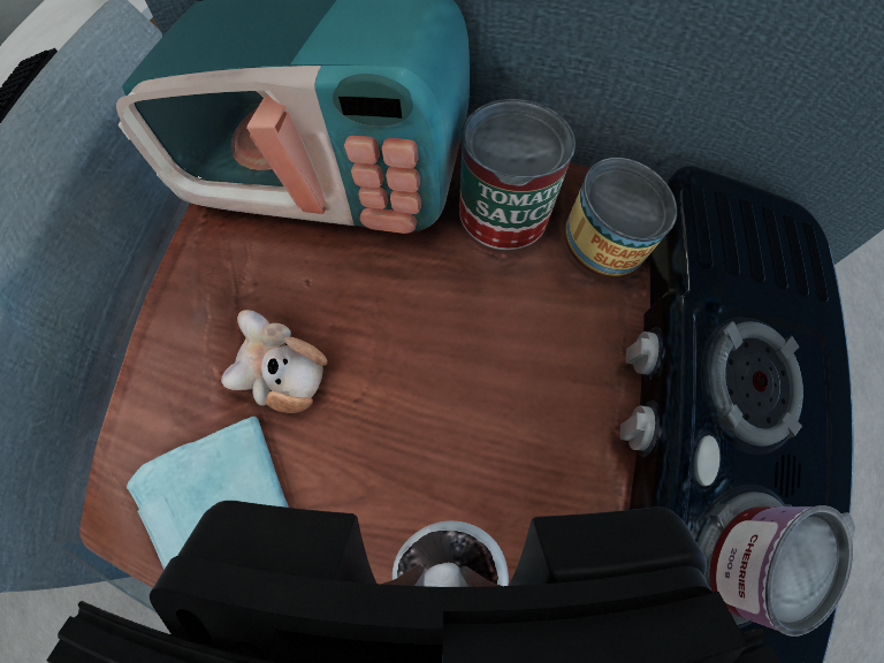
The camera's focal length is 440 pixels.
Query: Break down the path from the hand to the plush toy animal into its three gripper-frame parts. (Unit: millimetres)
Result: Left by 114 mm, up by 29 mm, forward by 126 mm.
Query: Which way, and how far, should the hand shift sideways to be centered on the stove knob near (647, 356) (millimetres)?
Result: Right by 125 mm.
Query: Compute the distance along the gripper's forward axis from the finger tips to the stove knob near (647, 356). (Unit: millimetres)
Result: 125 mm.
Query: Report the stove knob near (647, 356)'s offset above or below the gripper's aim line in the gripper's own frame. (Unit: millimetres)
Result: Up by 35 mm.
